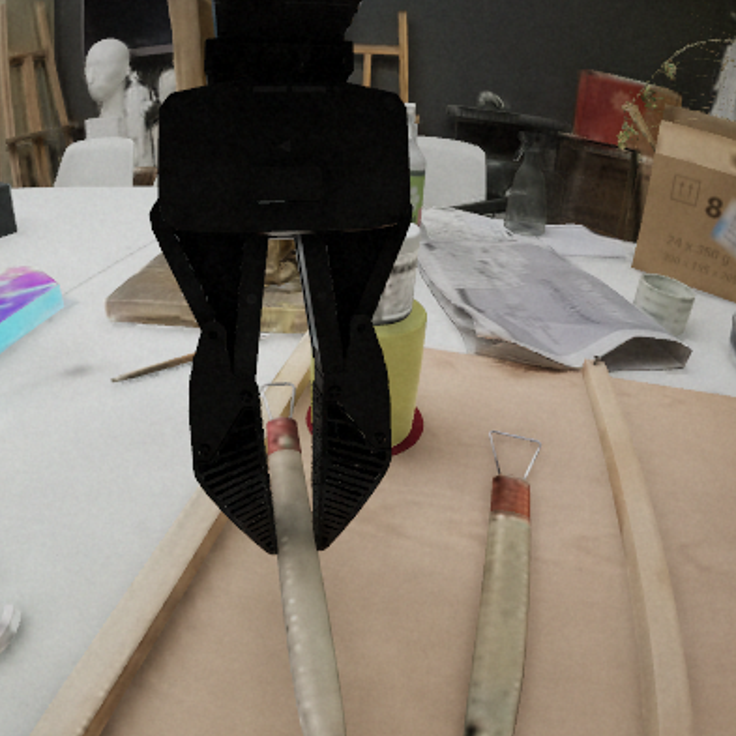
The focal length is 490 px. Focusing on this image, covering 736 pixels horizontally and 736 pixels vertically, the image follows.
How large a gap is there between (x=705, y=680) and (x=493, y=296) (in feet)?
1.607

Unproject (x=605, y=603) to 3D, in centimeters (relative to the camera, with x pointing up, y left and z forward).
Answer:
(-14.0, -14.1, 24.5)

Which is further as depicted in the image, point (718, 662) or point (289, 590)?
point (718, 662)

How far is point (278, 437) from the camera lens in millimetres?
249

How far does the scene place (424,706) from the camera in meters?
0.196

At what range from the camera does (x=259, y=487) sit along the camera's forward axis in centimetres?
17.3

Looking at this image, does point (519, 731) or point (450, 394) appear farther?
point (450, 394)

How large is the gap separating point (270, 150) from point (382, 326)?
0.594ft

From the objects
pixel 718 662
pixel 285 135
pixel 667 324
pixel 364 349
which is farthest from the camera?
pixel 667 324

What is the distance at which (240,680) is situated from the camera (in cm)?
19.9

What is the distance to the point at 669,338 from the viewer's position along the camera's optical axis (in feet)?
1.562

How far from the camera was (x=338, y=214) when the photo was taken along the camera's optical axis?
0.475 feet

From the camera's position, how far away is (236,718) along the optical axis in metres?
0.182

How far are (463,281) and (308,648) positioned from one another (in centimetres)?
54.6

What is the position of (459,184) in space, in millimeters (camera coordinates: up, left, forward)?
(668, -346, 1700)

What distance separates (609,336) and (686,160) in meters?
0.451

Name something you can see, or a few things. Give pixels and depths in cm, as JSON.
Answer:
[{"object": "grey printed papers", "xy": [547, 294], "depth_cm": 60.3}]

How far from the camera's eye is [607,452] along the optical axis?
352mm
